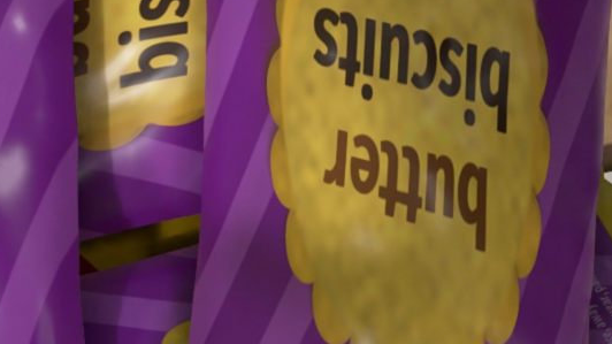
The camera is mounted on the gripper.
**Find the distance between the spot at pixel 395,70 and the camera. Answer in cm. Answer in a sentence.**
The depth of the spot at pixel 395,70 is 13.1 cm.

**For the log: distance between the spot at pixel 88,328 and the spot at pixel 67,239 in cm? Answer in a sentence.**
In the real scene, the spot at pixel 88,328 and the spot at pixel 67,239 are separated by 2.2 cm, point to point.

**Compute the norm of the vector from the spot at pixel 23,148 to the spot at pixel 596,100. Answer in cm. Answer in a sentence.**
Between the spot at pixel 23,148 and the spot at pixel 596,100, the distance is 9.2 cm.

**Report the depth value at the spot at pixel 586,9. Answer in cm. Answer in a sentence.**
Measured from the camera, the spot at pixel 586,9 is 13.7 cm away.

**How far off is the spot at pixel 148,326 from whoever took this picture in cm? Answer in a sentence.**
From the look of it, the spot at pixel 148,326 is 15.2 cm from the camera.

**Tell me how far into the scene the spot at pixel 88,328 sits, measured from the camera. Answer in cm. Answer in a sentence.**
In camera coordinates, the spot at pixel 88,328 has a depth of 15.4 cm.

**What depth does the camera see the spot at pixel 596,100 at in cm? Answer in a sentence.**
In camera coordinates, the spot at pixel 596,100 has a depth of 13.9 cm.

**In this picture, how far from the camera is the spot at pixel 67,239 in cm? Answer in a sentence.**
The camera sees the spot at pixel 67,239 at a depth of 13.9 cm.

